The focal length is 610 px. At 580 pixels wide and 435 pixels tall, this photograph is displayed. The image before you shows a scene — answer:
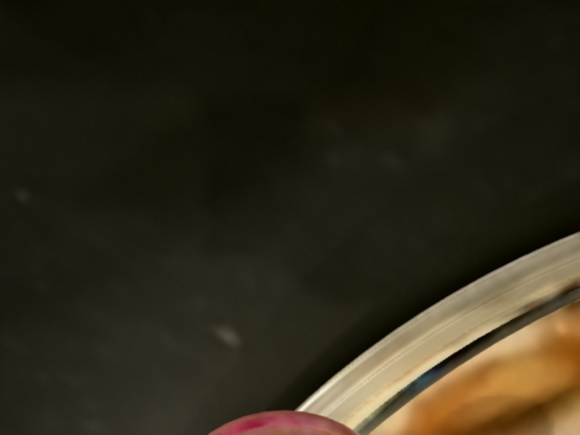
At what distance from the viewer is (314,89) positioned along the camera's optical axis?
0.397 ft

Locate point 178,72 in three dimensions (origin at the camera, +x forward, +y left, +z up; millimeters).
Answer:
(121, 22, 29)

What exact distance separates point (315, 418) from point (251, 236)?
0.165ft

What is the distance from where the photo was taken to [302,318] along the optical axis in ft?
0.411

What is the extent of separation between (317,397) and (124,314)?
0.043m

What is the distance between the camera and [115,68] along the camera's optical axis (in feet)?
0.397

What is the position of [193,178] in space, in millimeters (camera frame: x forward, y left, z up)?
(123, 19, 8)

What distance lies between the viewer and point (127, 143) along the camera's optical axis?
0.122m

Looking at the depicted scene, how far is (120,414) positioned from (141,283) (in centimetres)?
2.8

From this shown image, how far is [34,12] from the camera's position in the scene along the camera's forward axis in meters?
0.120

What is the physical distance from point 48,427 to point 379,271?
0.251ft

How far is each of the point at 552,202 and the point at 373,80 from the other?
44 millimetres

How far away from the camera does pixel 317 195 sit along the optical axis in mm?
123

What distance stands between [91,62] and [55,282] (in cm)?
4.5

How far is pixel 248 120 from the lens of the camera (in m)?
0.122

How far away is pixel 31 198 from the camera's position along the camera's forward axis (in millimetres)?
124

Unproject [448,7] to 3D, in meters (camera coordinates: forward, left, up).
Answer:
(0.119, -0.031, 0.041)

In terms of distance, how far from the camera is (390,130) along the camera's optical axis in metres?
0.122
